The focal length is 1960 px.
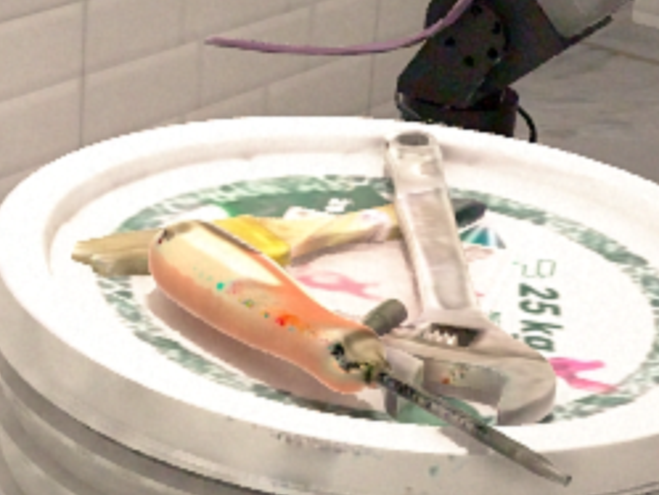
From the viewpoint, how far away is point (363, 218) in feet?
2.652

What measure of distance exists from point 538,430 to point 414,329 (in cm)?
8.4

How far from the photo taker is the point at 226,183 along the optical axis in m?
0.843

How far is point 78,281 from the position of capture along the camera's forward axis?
2.394ft

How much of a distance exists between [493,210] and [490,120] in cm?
20.0

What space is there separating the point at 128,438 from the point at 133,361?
26 mm

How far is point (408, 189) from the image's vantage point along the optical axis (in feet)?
2.686

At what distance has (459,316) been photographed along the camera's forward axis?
717 millimetres

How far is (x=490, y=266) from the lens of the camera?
0.794 meters

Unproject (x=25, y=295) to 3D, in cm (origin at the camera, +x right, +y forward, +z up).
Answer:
(-10.7, 68.4, -1.7)

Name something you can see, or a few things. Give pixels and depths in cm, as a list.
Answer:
- orange striped screwdriver [252, 295]: 67.8 cm
- silver adjustable wrench [472, 342]: 69.5 cm

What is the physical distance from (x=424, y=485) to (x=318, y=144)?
0.935ft

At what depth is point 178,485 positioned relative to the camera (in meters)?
0.639

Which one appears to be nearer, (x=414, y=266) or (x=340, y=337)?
(x=340, y=337)

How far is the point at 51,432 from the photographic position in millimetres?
669

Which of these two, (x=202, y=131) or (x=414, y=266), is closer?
(x=414, y=266)

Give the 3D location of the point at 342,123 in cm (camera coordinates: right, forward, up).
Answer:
(0.6, 88.4, 5.6)

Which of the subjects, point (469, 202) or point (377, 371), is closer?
point (377, 371)
